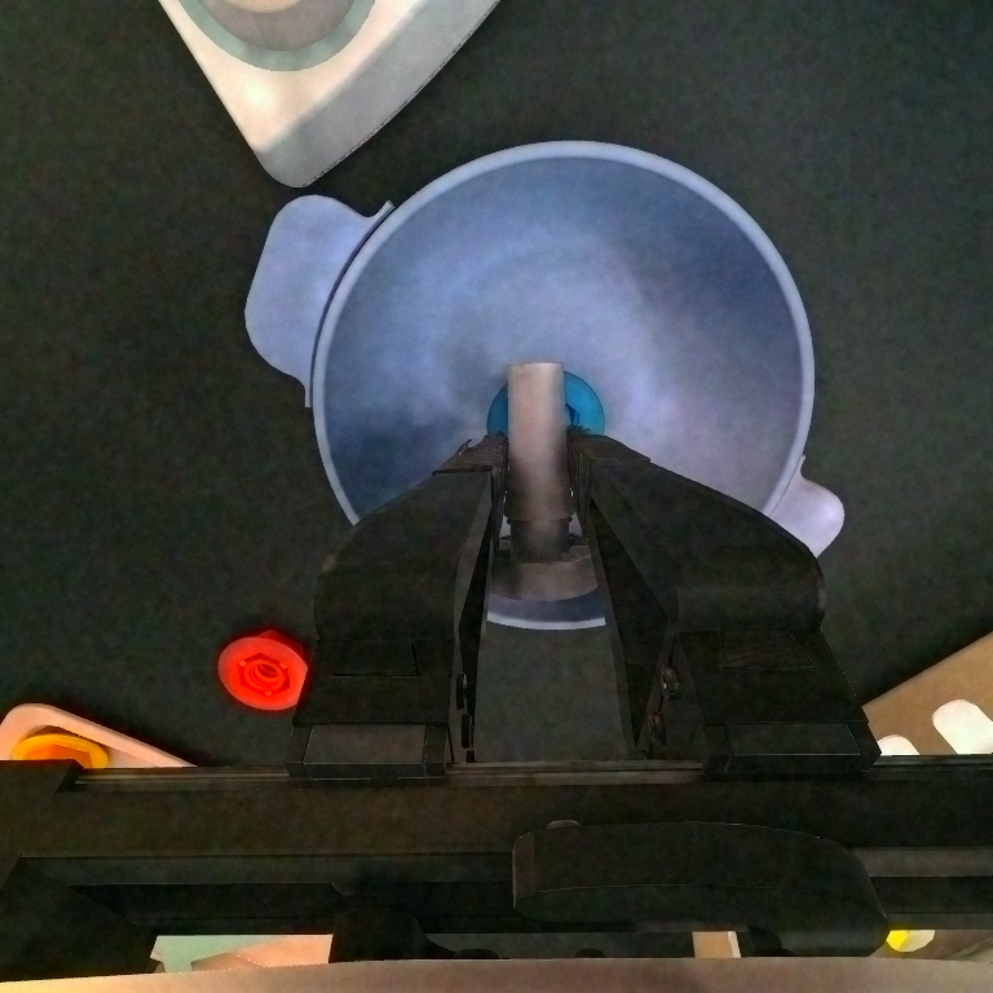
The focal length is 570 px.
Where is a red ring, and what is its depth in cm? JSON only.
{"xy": [266, 667], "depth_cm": 23.6}
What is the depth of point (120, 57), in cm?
15.4
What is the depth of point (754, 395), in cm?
15.5
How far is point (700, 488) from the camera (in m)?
0.100
